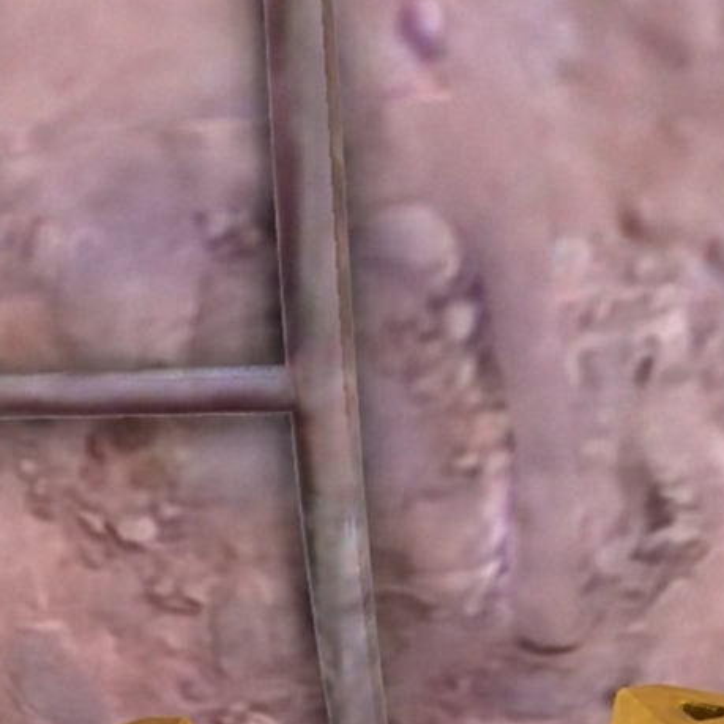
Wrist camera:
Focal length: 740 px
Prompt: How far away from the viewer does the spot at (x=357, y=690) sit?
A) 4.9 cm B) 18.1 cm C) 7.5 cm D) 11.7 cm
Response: D) 11.7 cm

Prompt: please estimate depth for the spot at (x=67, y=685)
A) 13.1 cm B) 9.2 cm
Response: A) 13.1 cm

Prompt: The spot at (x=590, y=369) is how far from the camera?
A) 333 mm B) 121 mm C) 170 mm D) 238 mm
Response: B) 121 mm

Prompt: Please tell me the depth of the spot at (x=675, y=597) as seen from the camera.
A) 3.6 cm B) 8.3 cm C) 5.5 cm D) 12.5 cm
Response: D) 12.5 cm

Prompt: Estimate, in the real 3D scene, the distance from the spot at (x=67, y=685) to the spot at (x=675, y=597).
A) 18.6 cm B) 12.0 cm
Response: B) 12.0 cm

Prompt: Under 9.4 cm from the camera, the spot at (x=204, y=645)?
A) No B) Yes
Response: A) No

